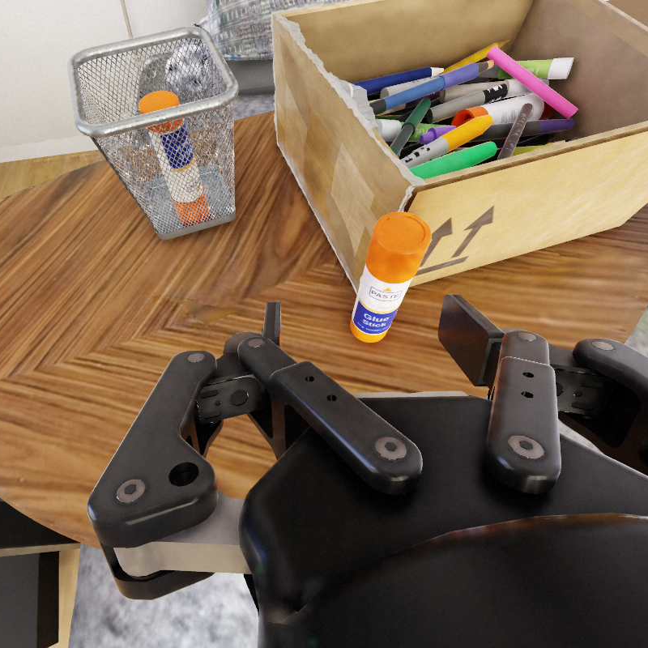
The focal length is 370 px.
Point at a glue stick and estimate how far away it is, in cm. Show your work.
Location: (375, 326)
Edge pixels: (355, 300), (395, 312)
Span in pixels = √((395 - 355)² + (312 - 300)²) = 42 px
Real span ≈ 2.6 cm
Depth = focal length · real span / span in pixels = 370 · 2.6 / 42 = 22.9 cm
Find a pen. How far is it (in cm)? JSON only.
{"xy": [409, 131], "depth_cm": 27.7}
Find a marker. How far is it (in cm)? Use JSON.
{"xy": [564, 68], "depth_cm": 29.1}
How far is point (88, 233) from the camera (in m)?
0.32
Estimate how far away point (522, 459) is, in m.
0.07
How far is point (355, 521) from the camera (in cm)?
6.4
